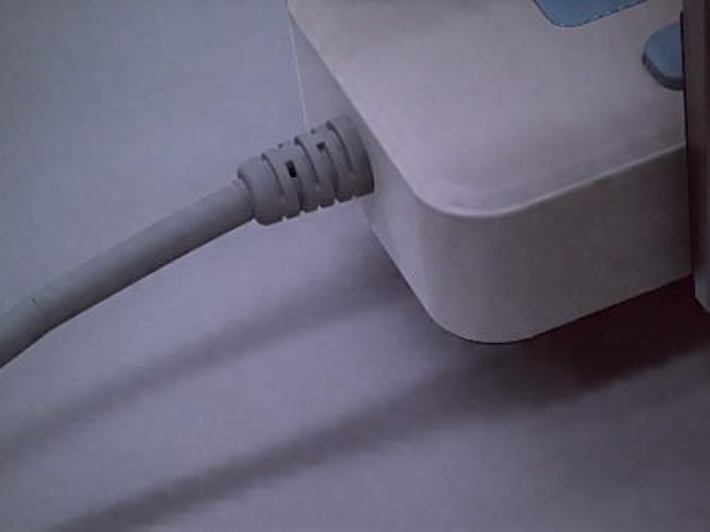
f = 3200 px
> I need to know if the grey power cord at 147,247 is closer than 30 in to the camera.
Yep
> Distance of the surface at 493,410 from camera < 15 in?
Nope
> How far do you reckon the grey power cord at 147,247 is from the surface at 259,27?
Measured point to point, the grey power cord at 147,247 and the surface at 259,27 are 4.0 in apart.
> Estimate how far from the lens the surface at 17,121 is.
Measured from the camera, the surface at 17,121 is 21.6 in away.
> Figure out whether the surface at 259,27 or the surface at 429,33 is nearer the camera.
In the depth comparison of the surface at 429,33 and the surface at 259,27, the closer one is the surface at 429,33.
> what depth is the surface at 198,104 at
From where the picture was taken, the surface at 198,104 is about 21.5 in away.
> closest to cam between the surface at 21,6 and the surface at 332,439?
Between the surface at 21,6 and the surface at 332,439, the lens is nearest to the surface at 332,439.
